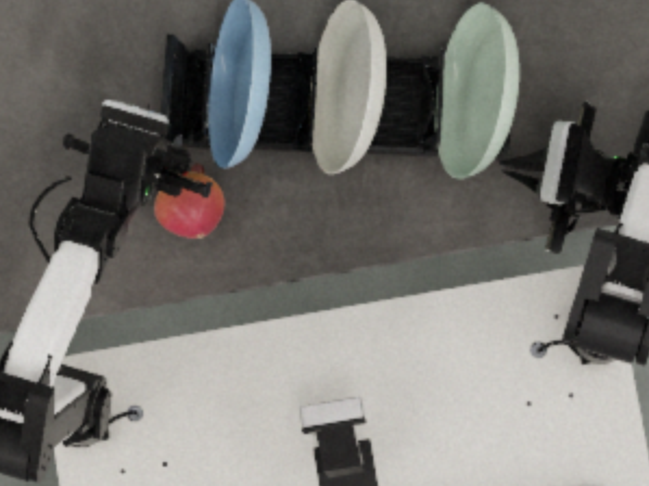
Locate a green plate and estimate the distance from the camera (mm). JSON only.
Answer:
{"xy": [469, 122], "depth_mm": 2792}

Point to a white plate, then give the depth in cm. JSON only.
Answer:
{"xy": [341, 139], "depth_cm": 279.9}

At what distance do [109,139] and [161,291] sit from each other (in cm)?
30.2

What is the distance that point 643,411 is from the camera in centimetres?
352.2

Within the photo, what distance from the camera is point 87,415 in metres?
2.69

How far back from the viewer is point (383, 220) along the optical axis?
2.83 metres

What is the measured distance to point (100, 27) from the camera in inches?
113.53

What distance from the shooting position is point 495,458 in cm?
278.2

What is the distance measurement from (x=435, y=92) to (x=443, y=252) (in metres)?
0.19

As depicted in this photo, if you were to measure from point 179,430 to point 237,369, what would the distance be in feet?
0.32

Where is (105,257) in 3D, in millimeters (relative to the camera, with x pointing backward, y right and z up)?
(-2568, -231, -15)

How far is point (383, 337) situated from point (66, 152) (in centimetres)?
43.2

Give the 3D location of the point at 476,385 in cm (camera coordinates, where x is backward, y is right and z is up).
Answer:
(-279.5, 17.3, -16.2)

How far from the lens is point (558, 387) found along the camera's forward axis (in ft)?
9.15

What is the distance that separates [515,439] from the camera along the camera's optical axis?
9.132ft

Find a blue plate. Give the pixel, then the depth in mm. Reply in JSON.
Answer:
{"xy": [237, 92], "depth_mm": 2822}

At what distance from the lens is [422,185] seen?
2.83 meters
